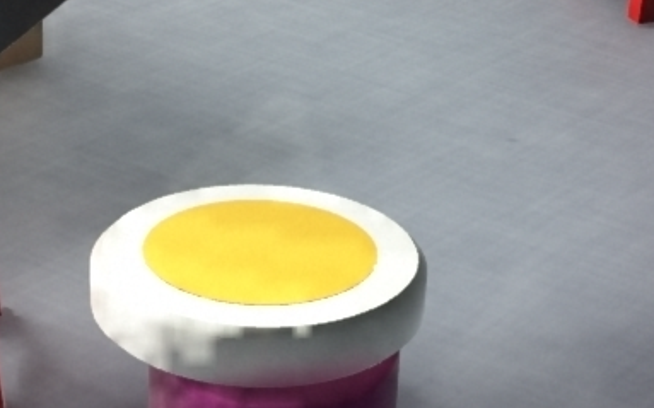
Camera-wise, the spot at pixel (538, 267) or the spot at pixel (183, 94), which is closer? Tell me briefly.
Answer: The spot at pixel (538, 267), I think.
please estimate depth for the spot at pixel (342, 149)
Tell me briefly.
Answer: That's 40.5cm.
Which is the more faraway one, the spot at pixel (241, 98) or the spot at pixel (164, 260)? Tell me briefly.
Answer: Farther: the spot at pixel (241, 98)
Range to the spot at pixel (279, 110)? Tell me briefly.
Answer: 42.2cm.
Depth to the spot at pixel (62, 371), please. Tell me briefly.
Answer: Estimated at 32.1cm.
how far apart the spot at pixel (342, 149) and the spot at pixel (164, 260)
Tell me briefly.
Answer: roughly 11.5cm
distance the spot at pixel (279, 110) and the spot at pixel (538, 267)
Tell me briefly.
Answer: They're about 8.3cm apart.
